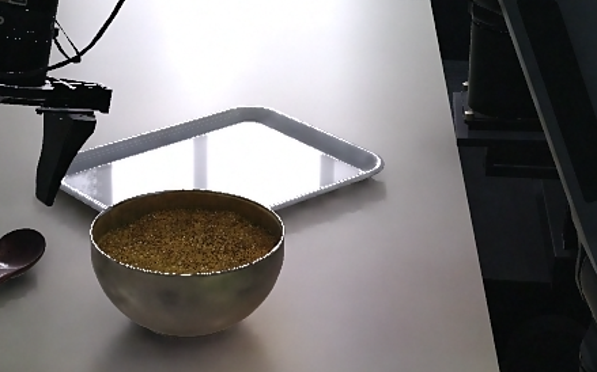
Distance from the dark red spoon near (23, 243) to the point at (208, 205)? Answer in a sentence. The 3D distance between the point at (208, 205) and the dark red spoon near (23, 243) comes to 0.16 metres.
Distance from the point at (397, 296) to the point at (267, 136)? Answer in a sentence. The 3D distance between the point at (267, 136) and the point at (397, 296) comes to 0.32 metres.
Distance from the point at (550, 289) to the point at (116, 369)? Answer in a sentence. The 3D distance between the point at (116, 369) and the point at (550, 289) comes to 1.42 metres.
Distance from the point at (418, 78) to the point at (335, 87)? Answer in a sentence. The 3D distance between the point at (335, 87) and the point at (418, 78) comes to 0.09 metres.
